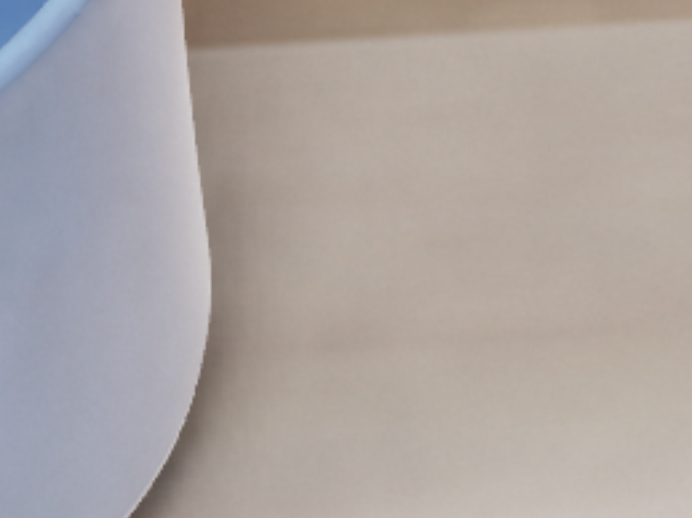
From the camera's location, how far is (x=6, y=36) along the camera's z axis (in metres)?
0.502

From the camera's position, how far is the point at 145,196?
0.434 m

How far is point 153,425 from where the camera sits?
1.536ft

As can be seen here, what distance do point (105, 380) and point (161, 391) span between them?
0.018 metres

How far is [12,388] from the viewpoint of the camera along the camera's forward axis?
0.433 meters

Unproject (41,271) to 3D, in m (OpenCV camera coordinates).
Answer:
(-0.026, 0.001, 0.420)

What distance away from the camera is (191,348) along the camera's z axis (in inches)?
18.61

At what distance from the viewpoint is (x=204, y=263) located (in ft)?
1.560

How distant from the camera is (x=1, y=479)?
446 millimetres

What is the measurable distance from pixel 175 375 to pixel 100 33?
7.5cm

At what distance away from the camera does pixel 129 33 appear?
408 millimetres

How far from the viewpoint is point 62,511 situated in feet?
1.510

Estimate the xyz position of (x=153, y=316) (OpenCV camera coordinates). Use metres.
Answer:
(-0.018, 0.005, 0.453)

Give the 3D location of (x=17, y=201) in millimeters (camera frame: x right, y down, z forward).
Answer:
(-27, -5, 407)
